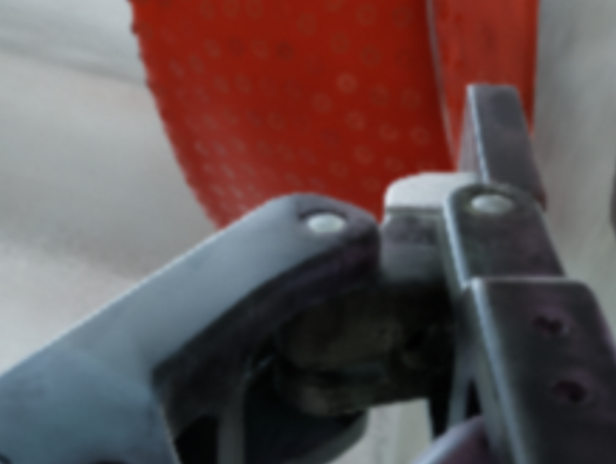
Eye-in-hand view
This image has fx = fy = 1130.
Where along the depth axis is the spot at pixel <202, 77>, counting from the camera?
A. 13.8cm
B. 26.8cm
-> B
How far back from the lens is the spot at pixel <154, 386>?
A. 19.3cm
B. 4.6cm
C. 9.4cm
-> C
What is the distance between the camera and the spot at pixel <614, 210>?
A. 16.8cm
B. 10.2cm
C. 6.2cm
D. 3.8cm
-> A
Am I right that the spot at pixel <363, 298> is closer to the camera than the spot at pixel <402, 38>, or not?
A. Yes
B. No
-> A
